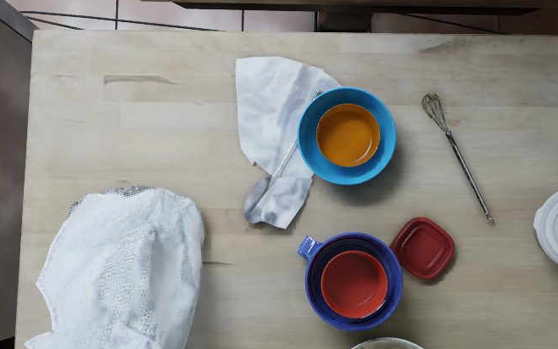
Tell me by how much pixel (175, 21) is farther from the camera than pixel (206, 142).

around 37.6 inches

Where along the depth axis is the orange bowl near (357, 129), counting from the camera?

around 29.8 inches

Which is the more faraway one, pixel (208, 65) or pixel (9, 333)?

pixel (9, 333)

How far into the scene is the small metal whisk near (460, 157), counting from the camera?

around 29.4 inches

